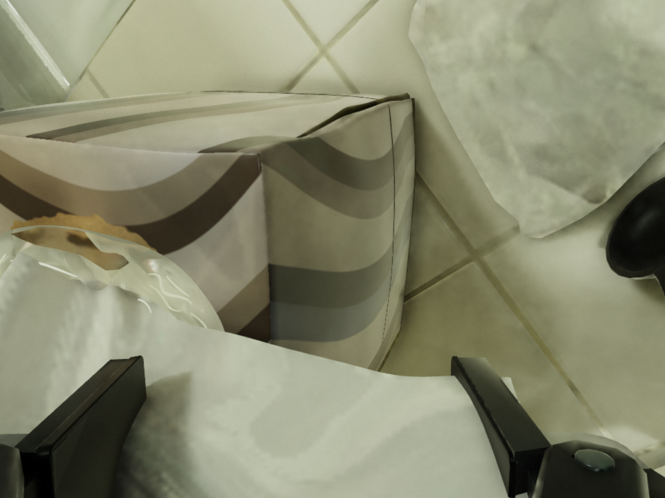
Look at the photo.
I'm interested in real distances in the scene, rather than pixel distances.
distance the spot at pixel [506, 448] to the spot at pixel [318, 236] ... 0.088 m
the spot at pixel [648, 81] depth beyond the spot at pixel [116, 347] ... 0.060 m
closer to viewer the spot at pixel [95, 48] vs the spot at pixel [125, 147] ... the spot at pixel [125, 147]
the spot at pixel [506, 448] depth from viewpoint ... 0.079 m
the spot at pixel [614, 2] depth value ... 0.191 m
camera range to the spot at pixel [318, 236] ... 0.156 m
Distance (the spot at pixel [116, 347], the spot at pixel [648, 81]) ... 0.190 m
